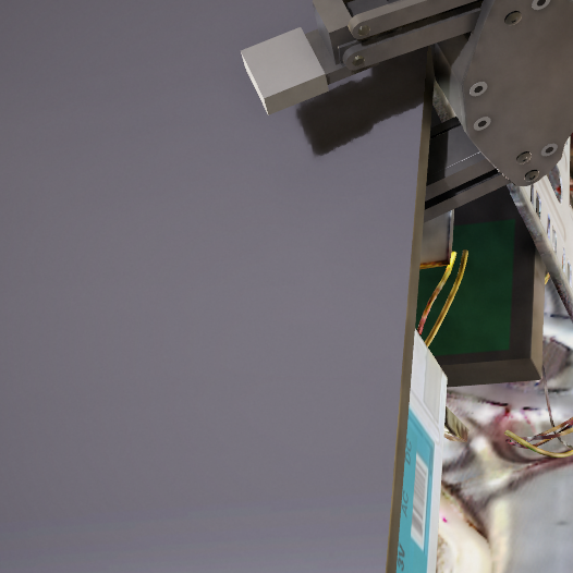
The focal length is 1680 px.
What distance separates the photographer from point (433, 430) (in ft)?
1.66

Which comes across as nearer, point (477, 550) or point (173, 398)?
point (173, 398)

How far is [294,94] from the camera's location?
0.43 meters

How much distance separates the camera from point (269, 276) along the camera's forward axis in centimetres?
45.3

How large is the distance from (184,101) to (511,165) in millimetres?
98

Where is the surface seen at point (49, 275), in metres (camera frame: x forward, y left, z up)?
(0.482, 0.068, 0.003)

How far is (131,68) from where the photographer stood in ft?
1.69

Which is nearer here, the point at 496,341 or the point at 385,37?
the point at 385,37

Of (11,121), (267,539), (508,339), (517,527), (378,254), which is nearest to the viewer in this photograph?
(267,539)

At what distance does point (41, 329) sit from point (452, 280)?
0.795 feet

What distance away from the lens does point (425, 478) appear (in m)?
0.49

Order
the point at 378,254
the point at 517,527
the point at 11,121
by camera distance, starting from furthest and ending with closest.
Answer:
the point at 517,527 > the point at 11,121 > the point at 378,254

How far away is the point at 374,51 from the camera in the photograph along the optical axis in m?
0.42

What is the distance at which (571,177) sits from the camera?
31.29 inches

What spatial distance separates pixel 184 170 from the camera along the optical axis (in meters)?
0.48

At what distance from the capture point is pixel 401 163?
1.496ft

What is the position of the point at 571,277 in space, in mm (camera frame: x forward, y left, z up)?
(714, -121, 4)

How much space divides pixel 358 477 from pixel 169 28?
0.568 feet

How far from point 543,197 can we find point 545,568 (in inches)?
7.24

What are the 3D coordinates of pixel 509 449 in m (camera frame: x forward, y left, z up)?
(0.800, -0.106, -0.077)

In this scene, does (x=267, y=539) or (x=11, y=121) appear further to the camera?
(x=11, y=121)

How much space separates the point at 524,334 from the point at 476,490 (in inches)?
6.53

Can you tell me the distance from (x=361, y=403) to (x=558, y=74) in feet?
0.35
